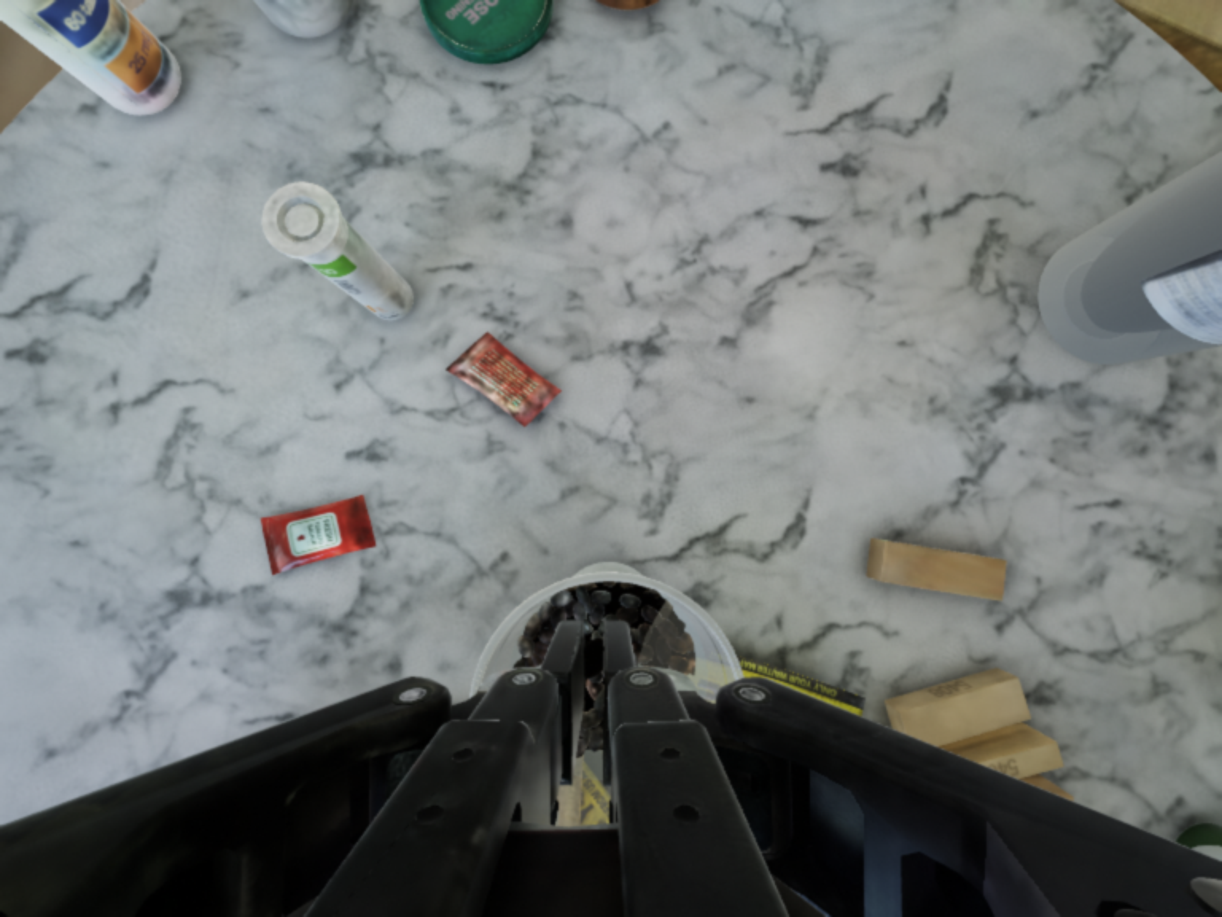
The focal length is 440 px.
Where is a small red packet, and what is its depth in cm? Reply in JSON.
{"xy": [489, 368], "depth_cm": 27.6}
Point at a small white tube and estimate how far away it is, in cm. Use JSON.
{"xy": [392, 293], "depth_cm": 26.0}
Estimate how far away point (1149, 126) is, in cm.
30.1
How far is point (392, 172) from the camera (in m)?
0.291
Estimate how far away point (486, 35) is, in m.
0.291
